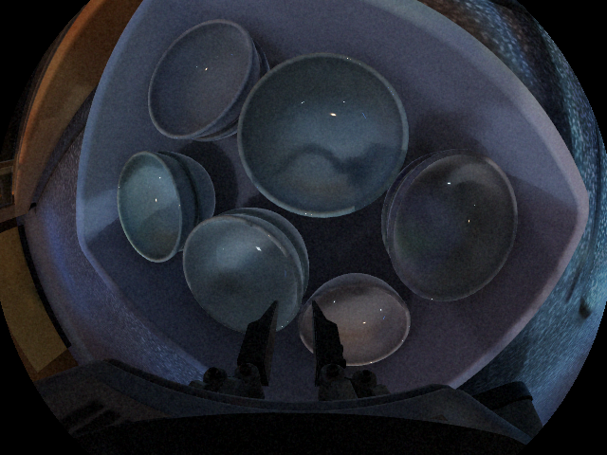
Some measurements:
distance from camera to the spot at pixel (313, 24)?
About 99 millimetres
Find the distance between the spot at pixel (295, 162) and the spot at pixel (111, 279).
About 223 millimetres
In this image, which is closer: the spot at pixel (104, 196) or the spot at pixel (337, 26)?
The spot at pixel (337, 26)
